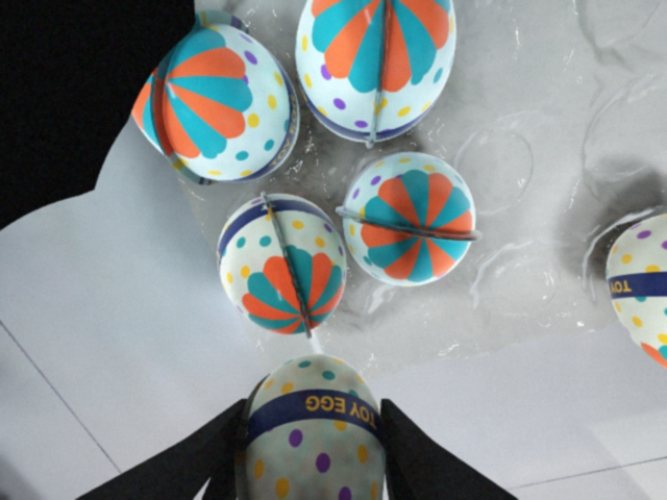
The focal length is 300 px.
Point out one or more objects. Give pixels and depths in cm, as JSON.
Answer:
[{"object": "toy egg", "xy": [293, 279], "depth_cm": 8.7}]

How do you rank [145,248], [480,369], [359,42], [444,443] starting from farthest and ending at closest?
[444,443], [480,369], [145,248], [359,42]

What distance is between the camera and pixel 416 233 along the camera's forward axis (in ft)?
0.257

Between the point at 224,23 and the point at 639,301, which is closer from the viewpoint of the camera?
the point at 224,23

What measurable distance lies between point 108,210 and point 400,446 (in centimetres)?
16.1

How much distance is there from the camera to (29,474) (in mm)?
212

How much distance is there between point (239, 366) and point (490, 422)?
163 mm

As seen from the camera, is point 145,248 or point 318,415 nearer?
point 318,415

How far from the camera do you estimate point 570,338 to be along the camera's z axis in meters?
0.172

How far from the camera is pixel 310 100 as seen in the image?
95 millimetres

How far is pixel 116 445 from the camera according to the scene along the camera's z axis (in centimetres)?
20.2

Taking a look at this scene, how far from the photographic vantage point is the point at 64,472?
211 mm

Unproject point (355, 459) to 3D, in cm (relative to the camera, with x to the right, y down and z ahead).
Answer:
(0.6, 5.7, 8.2)

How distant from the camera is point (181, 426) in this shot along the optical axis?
196 mm

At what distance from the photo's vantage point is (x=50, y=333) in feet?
0.566

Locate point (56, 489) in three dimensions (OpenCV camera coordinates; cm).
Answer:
(-19.8, 17.1, 21.7)

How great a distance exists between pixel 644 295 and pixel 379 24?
0.138 m

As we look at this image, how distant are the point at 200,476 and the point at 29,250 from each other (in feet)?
0.523
